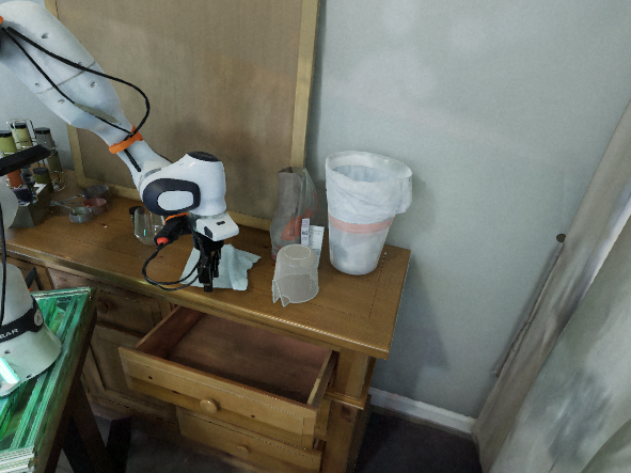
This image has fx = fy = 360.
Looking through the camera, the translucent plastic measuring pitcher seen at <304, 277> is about 95.8 cm away.
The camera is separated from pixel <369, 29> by 101.4 cm.
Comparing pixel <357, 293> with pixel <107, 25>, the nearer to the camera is pixel <357, 293>.
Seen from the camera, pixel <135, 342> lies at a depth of 127.8 cm.
